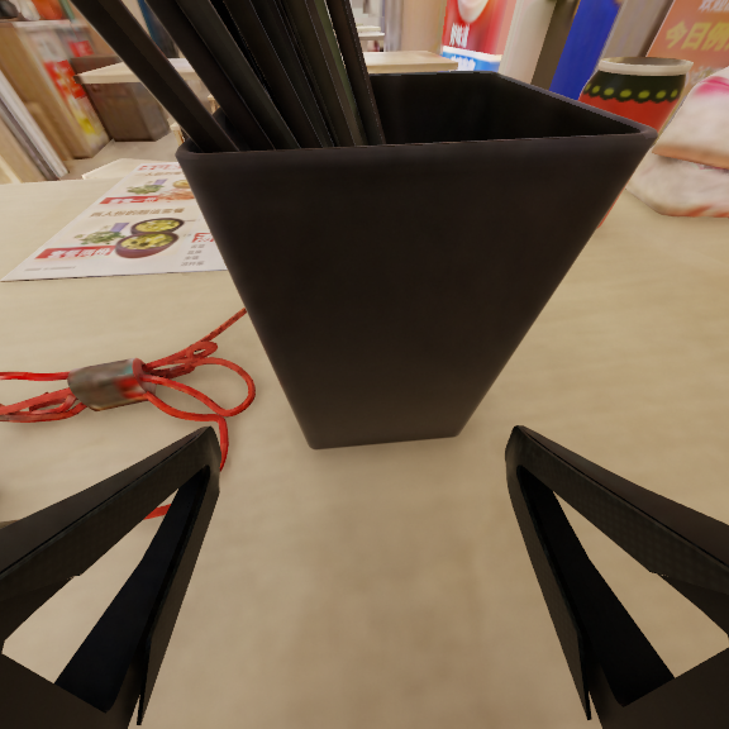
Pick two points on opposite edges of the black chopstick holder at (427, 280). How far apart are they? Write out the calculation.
Physical span ≈ 13.1 cm
Edge pixels: (400, 73), (475, 411)
Apparent span = √((475 − 400)² + (411 − 73)²) = 346 px
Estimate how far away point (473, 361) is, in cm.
10.0
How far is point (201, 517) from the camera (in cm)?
8.4
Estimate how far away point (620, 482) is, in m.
0.063
